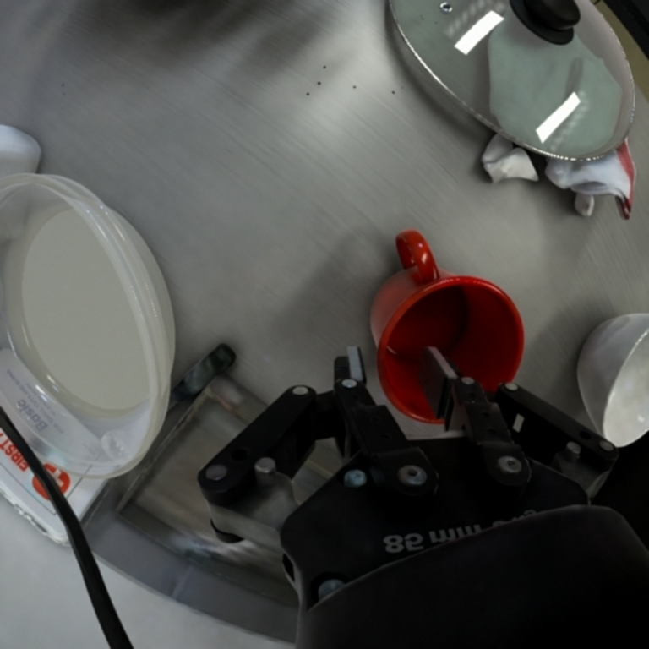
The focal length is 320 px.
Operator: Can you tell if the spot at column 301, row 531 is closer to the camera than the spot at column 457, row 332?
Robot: Yes
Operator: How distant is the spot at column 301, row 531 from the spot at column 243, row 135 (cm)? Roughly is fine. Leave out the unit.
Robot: 24
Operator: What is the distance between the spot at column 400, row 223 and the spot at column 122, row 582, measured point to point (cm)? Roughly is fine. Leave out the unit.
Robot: 48
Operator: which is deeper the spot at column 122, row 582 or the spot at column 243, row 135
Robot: spot at column 122, row 582
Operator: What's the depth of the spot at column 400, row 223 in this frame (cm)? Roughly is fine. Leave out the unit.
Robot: 22
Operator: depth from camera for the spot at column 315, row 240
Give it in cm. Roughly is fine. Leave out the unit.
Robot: 23
